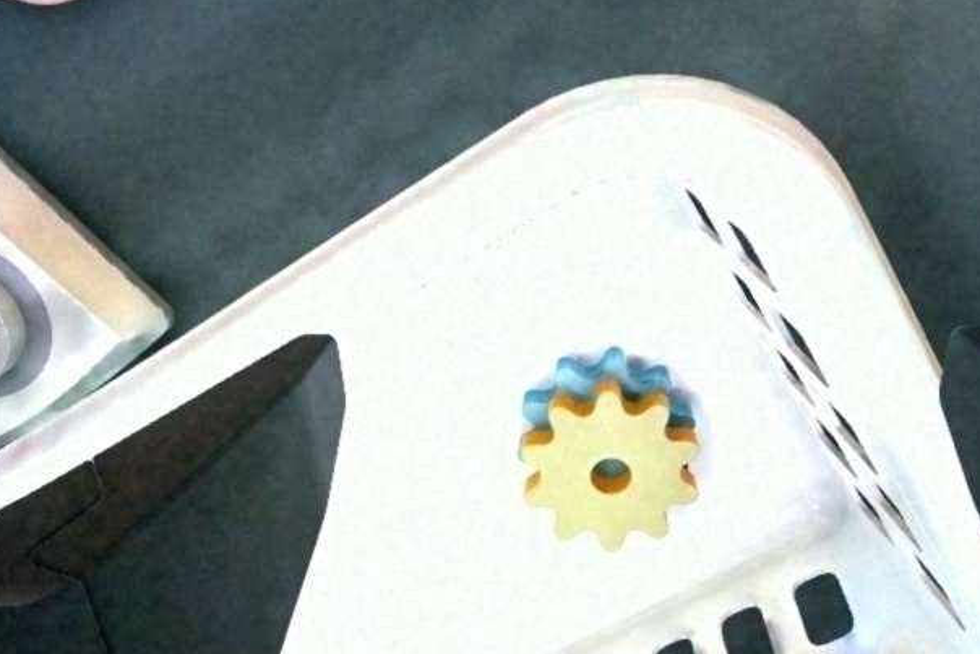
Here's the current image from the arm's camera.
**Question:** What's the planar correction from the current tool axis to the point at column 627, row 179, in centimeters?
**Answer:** Right by 0.8cm, then down by 3.2cm.

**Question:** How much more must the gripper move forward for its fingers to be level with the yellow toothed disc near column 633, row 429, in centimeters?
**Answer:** 12.4cm.

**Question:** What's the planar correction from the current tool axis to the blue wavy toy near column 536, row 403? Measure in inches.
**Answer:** Left by 0.7in, then down by 3.7in.

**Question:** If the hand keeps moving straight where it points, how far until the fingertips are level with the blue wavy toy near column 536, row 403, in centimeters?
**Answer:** 13.5cm.

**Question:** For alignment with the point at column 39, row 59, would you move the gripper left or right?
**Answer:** Left.

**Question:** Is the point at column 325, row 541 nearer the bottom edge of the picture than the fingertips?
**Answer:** Yes.

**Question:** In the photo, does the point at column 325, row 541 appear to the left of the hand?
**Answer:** Yes.

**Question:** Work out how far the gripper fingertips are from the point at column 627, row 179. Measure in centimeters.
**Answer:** 15.7cm.

